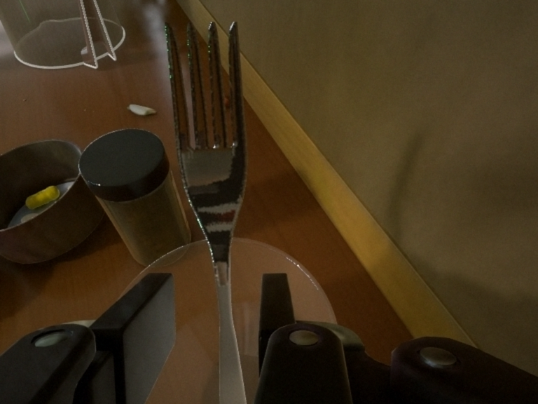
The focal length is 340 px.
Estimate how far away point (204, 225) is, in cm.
11.6
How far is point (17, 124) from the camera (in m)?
0.334
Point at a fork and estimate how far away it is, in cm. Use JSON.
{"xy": [208, 172], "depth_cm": 11.3}
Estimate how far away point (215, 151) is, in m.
0.110
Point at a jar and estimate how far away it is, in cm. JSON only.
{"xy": [164, 218], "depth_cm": 20.3}
